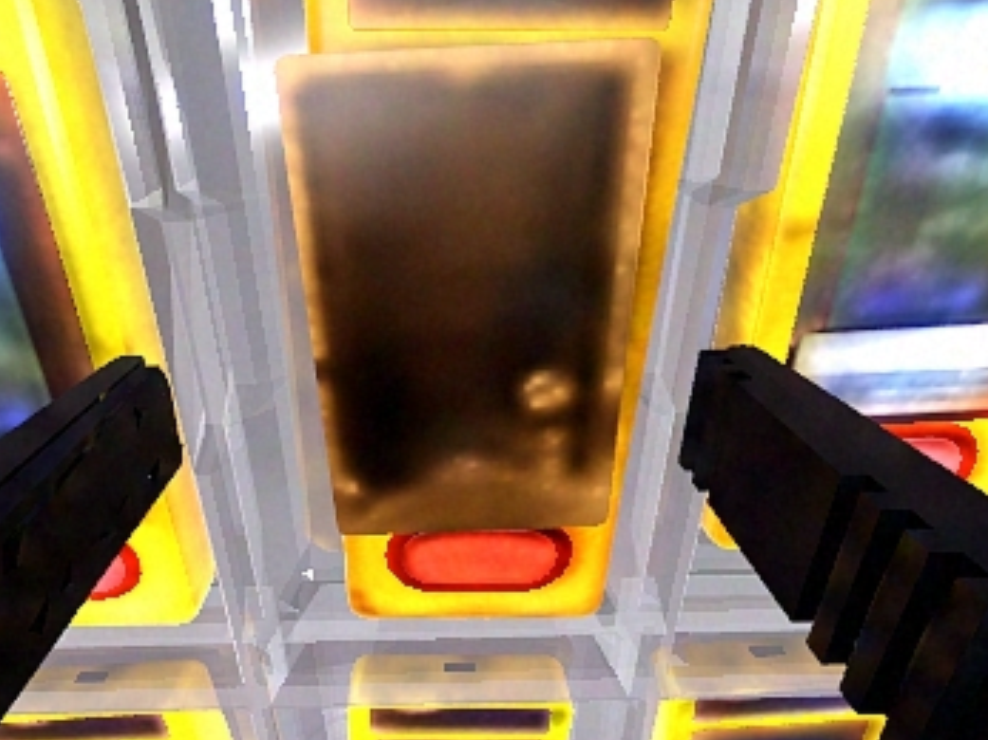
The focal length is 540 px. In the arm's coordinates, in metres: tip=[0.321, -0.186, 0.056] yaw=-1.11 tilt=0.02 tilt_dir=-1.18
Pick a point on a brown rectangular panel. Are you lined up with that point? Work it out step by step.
Brown rectangular panel: pixel (502, 172)
Where the gripper would land: (429, 330)
Offset right in the image ≈ 0.011 m
Offset up in the image ≈ 0.026 m
Image right, in the arm's axes = (cos(yaw), sin(yaw)) = (cos(-1.11), sin(-1.11)) = (0.445, -0.896)
Image up, in the arm's axes = (-sin(yaw), cos(yaw)) = (0.896, 0.445)
Move = offset right · image right + offset up · image up = 0.011 · (0.445, -0.896) + 0.026 · (0.896, 0.445) = (0.028, 0.002) m
New position = tip + move = (0.321, -0.186) + (0.028, 0.002) = (0.349, -0.184) m
Distance to move = √(0.028² + 0.002²) = 0.028 m
Lined up (within 0.02 m)? 0.028 ≥ 0.02, so no
